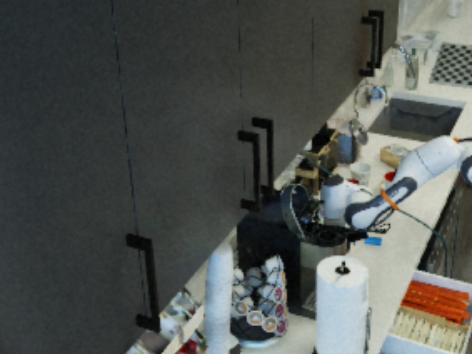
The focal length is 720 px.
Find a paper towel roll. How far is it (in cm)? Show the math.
Pixel: (339, 346)
Edges: (317, 309), (366, 311)
Span in pixels = √((366 − 317)² + (311 − 309)²) = 49 px
Actual span ≈ 13.7 cm
Distance = focal length × actual span / span in pixels = 720 × 13.7 / 49 = 201.3 cm
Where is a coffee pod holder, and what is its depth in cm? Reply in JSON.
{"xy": [249, 318], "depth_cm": 219.9}
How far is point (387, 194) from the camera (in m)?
2.309
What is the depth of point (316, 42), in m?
2.106
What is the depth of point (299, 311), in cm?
235.2
